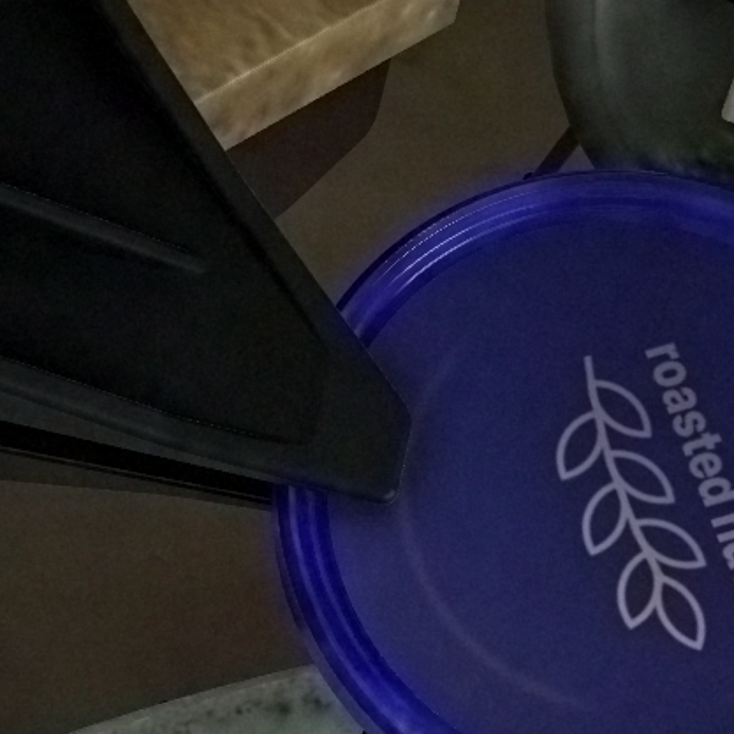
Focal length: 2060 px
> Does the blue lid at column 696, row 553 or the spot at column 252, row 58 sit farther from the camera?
spot at column 252, row 58
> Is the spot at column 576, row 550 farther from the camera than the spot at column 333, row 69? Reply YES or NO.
NO
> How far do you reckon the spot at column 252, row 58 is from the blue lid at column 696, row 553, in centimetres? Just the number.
40.6
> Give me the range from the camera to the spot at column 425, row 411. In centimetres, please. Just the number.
25.9
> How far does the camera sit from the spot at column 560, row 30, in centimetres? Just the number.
94.9
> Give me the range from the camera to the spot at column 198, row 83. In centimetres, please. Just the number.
62.7
